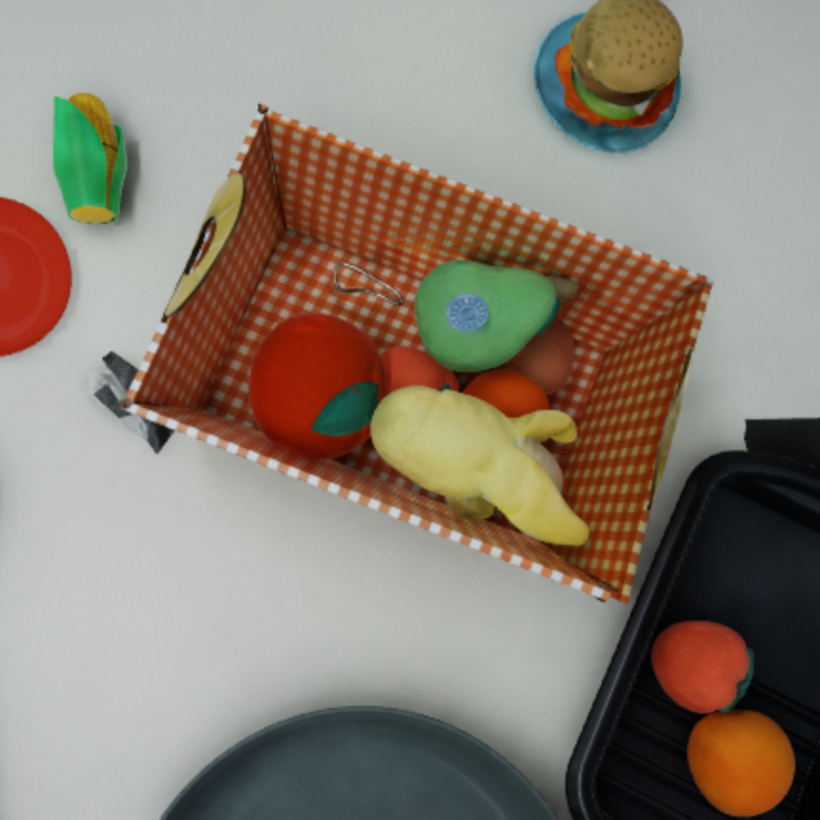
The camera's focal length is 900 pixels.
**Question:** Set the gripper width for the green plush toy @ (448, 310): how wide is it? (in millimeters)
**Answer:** 76 mm

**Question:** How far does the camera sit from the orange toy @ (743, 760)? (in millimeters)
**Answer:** 481 mm

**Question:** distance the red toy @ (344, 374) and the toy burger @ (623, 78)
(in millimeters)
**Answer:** 262 mm

